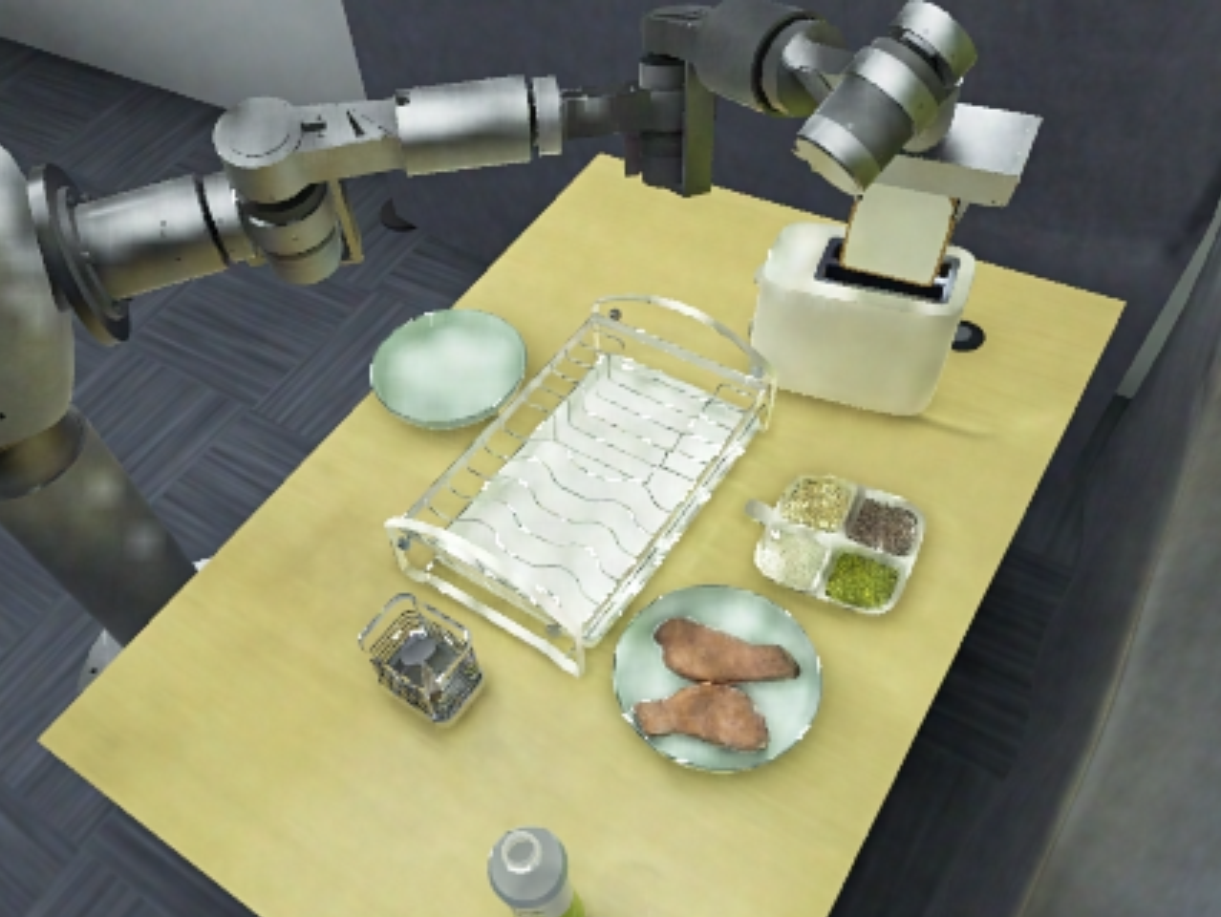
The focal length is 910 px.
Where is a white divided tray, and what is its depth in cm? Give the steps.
Pixel: (824, 557)
Edge pixels: (745, 510), (910, 565)
Span in the image = sqrt((910 - 745)^2 + (565 - 510)^2) = 174 px
Real span: about 18.4 cm
Distance = focal length * real span / span in the image = 910 * 18.4 / 174 = 96.2 cm
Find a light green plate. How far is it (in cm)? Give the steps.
Pixel: (717, 603)
Edge pixels: (613, 679), (822, 679)
Span in the image = 822 - 613 = 209 px
Real span: about 20.9 cm
Distance = focal length * real span / span in the image = 910 * 20.9 / 209 = 91.0 cm
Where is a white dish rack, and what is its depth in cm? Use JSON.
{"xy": [494, 563], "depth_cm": 90.1}
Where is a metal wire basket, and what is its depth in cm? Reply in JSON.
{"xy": [465, 683], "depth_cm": 97.4}
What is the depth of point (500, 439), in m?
1.170
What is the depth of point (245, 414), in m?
2.307
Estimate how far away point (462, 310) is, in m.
1.266
